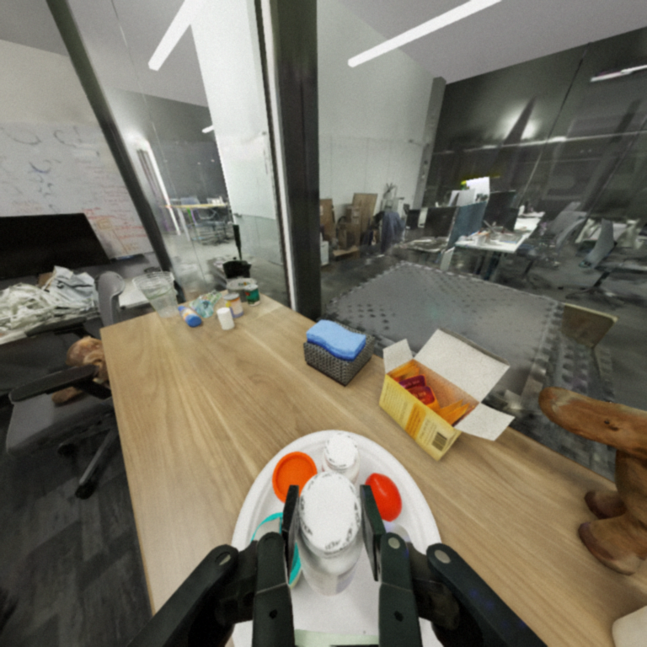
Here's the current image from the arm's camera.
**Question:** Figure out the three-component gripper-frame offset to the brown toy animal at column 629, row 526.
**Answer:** 28.4 centimeters to the right; 6.7 centimeters down; 6.7 centimeters forward

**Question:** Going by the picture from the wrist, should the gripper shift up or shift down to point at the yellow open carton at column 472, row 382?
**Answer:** up

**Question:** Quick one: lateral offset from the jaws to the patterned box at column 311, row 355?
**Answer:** 2.9 centimeters to the left

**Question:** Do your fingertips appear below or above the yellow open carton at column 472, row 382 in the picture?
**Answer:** below

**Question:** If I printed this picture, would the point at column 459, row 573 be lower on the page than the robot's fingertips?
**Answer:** yes

